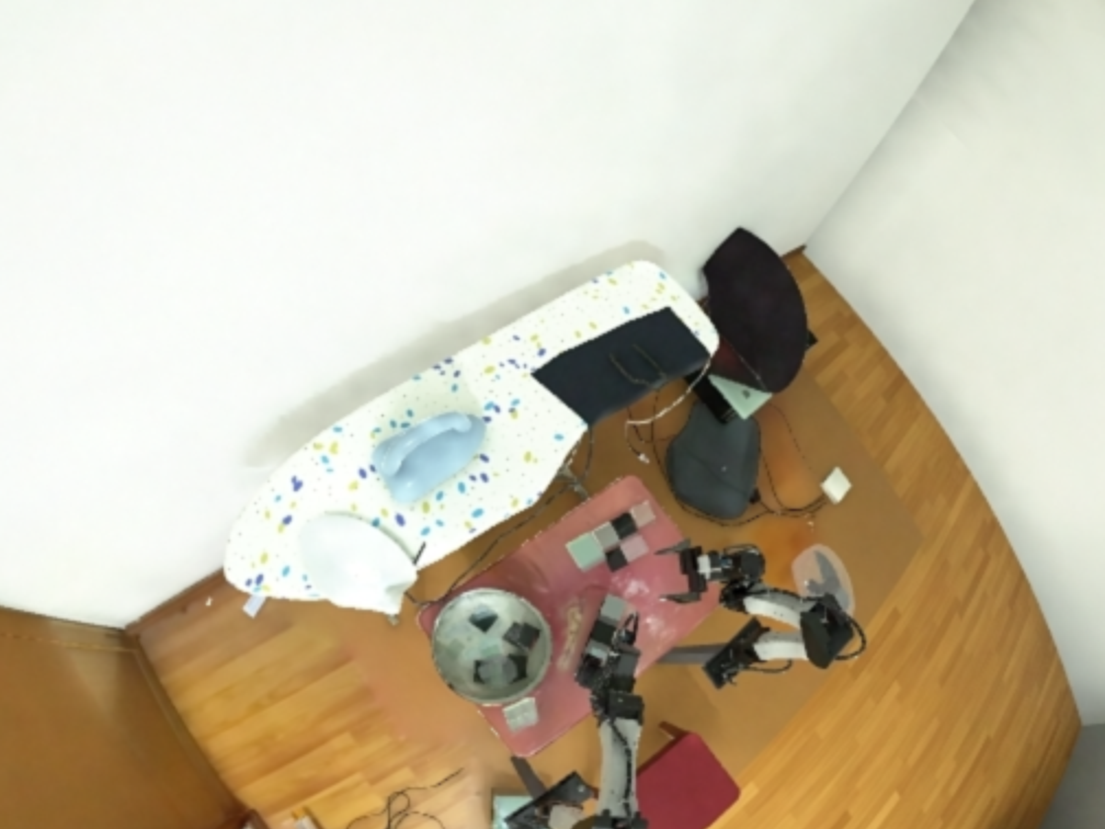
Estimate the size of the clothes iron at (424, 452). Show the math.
Real size ≈ 21.4 cm
Opposite edges: (383, 481), (480, 416)
Apparent size = sqrt((480 - 383)^2 + (481 - 416)^2) = 117 px
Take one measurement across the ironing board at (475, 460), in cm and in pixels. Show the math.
Real size ≈ 34.2 cm
Opposite edges: (418, 375), (512, 515)
Apparent size = sqrt((512 - 418)^2 + (515 - 375)^2) = 169 px
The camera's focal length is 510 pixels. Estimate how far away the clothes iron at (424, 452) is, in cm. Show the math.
Depth = focal length * real size / apparent size = 510 * 21.4 / 117 = 93.3 cm
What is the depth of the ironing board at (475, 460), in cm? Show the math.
Depth = focal length * real size / apparent size = 510 * 34.2 / 169 = 103.2 cm
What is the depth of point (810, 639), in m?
0.824
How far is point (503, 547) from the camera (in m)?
1.774
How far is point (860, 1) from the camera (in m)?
0.838
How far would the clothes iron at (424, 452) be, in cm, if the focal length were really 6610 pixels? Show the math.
Depth = focal length * real size / apparent size = 6610 * 21.4 / 117 = 1209.0 cm
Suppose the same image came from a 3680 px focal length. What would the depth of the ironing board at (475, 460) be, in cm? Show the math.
Depth = focal length * real size / apparent size = 3680 * 34.2 / 169 = 744.7 cm
